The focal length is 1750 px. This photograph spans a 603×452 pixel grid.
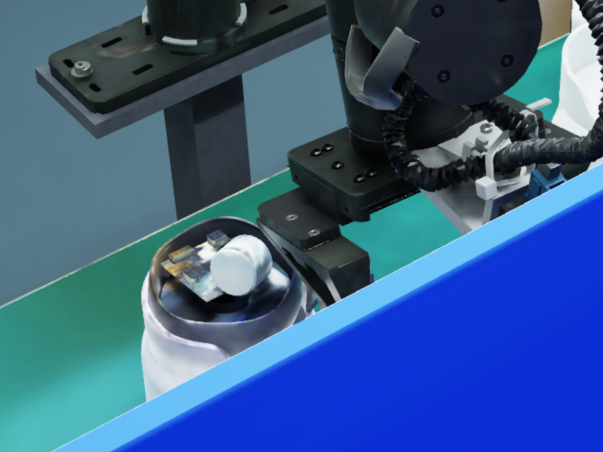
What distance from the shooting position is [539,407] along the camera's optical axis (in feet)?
1.621

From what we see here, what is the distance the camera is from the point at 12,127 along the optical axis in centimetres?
239.4

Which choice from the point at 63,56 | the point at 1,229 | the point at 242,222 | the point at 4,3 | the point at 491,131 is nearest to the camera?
the point at 491,131

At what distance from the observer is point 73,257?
2.187m

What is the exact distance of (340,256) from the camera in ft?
2.478

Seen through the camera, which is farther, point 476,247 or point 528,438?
point 528,438

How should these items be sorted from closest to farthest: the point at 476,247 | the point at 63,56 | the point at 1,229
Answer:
the point at 476,247, the point at 63,56, the point at 1,229

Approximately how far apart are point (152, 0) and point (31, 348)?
27.6 cm

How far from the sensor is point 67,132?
2.379 meters

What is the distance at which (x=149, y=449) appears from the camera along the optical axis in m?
0.404

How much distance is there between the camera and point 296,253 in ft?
2.541

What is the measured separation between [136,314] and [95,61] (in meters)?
0.225

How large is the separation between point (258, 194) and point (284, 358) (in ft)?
2.228

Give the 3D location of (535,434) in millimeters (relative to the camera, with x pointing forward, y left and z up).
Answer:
(500, -67, -60)

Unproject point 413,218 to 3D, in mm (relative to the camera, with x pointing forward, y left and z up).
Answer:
(1072, -69, 5)

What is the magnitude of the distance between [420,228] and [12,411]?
0.272 meters

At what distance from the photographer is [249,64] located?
3.901ft

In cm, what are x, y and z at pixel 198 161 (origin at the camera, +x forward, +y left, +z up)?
(123.7, 7.3, 4.5)

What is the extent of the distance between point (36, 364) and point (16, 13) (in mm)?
1682

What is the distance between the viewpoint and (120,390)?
97.3cm

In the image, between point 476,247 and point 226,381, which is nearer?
point 226,381

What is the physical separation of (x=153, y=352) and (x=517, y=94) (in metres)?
0.402
